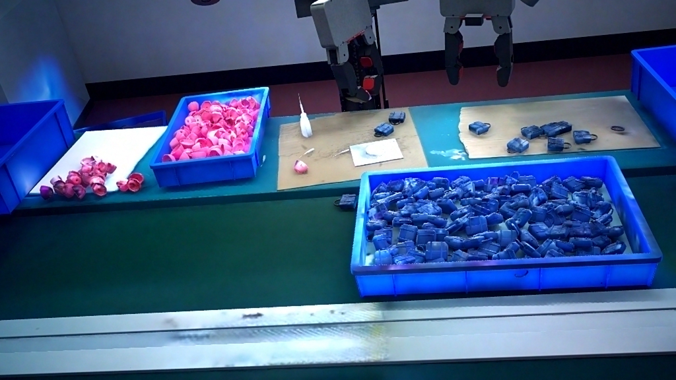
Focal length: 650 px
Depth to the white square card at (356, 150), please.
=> About 167 cm.
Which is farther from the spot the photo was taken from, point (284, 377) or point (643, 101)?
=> Point (643, 101).
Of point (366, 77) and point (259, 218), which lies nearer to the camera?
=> Point (259, 218).
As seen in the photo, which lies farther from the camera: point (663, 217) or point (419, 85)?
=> Point (419, 85).
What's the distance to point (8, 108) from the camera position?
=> About 193 cm.
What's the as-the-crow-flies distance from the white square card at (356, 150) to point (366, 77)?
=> About 23 cm.
